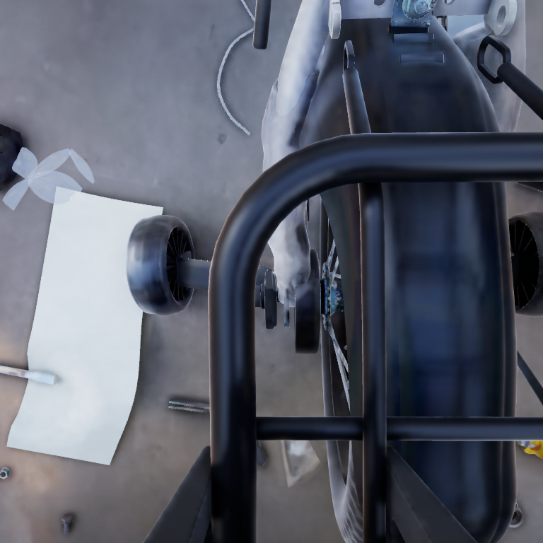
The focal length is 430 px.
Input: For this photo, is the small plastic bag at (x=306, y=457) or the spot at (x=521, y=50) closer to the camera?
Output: The spot at (x=521, y=50)
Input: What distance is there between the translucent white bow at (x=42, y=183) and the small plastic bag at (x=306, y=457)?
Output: 43.9cm
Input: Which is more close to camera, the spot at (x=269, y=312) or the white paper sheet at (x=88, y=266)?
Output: The spot at (x=269, y=312)
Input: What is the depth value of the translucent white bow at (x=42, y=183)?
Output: 49.4cm
